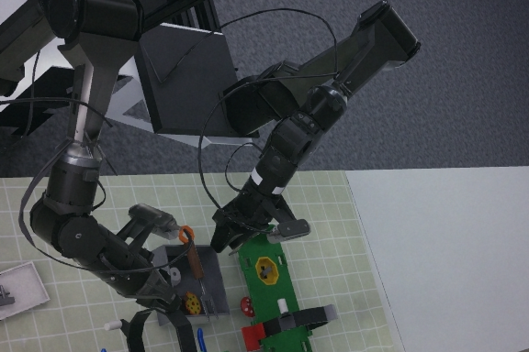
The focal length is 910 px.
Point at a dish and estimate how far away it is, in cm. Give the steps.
Location: (24, 295)
Edges: (9, 269), (25, 310)
Size in the image = √((25 − 9)² + (310 − 269)²) = 44 px
Physical size ≈ 6.5 cm
Distance = focal length × physical size / size in the image = 910 × 6.5 / 44 = 134.4 cm
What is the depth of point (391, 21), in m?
1.434
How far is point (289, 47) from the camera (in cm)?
327.7
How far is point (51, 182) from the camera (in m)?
1.064
